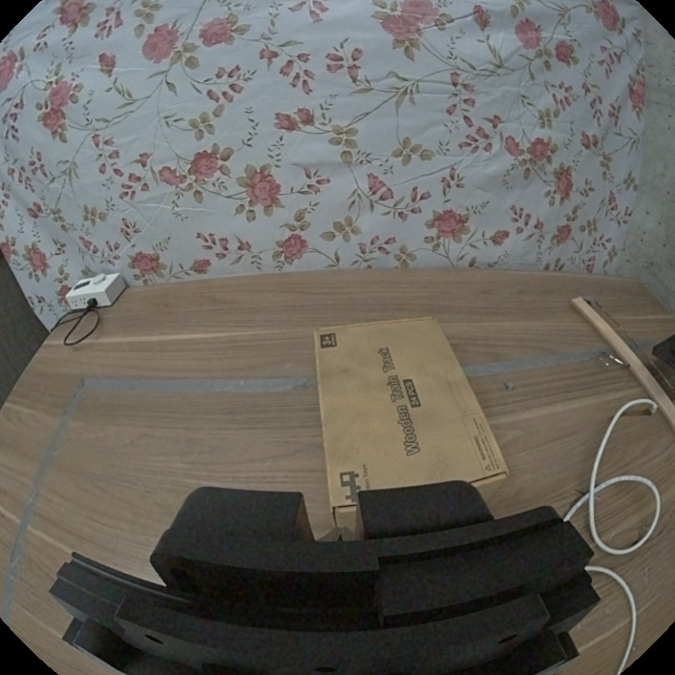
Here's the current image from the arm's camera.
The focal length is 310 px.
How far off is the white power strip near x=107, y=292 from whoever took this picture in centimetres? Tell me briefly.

It's roughly 49.5 cm from the lens.

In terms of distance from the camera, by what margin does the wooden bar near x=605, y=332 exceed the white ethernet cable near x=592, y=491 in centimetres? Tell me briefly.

The wooden bar near x=605, y=332 sits 19.0 cm further back.

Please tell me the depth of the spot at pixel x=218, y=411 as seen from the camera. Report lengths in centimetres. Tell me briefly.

The spot at pixel x=218, y=411 sits about 33.3 cm away.

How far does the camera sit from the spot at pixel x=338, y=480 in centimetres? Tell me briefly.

The spot at pixel x=338, y=480 sits about 20.9 cm away.

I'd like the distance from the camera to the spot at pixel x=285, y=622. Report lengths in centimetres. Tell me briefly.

It's roughly 2.6 cm from the lens.

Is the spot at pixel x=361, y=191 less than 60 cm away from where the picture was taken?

Yes

